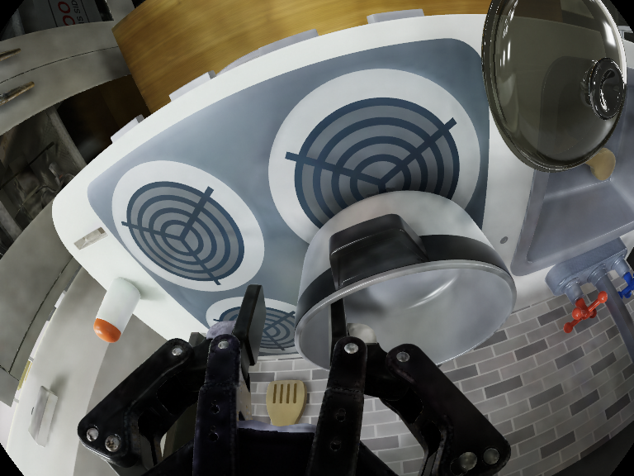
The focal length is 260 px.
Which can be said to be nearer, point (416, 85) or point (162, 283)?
point (416, 85)

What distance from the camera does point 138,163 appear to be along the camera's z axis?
12.1cm

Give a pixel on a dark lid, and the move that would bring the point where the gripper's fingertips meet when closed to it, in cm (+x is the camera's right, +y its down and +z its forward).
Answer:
(555, 113), offset (11.9, -8.8, -6.1)

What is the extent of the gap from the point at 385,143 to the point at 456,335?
13.9 centimetres

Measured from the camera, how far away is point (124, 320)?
181 millimetres

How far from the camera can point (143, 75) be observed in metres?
0.476

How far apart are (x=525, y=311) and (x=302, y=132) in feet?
0.993

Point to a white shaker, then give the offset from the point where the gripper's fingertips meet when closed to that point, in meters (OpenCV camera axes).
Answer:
(121,300), offset (-0.165, 0.025, 0.050)

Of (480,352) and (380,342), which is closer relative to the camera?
(380,342)

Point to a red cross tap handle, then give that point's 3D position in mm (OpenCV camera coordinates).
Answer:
(581,311), at (230, 64, 135)

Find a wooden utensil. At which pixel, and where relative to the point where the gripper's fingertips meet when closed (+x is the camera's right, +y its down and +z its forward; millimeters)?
(286,396), offset (-22, 141, 113)

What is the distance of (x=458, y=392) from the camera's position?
65 millimetres

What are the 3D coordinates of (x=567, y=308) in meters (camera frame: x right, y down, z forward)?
(0.298, 0.084, 0.199)

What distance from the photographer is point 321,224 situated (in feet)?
0.497

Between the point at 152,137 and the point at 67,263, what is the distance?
50.9cm

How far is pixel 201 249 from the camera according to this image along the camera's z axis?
0.167m

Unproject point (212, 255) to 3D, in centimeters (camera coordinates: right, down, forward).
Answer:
(-7.3, 1.2, 17.1)

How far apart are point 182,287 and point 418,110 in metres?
0.212

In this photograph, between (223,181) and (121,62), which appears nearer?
(223,181)

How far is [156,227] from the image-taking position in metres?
0.154

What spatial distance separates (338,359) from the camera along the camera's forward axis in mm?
82
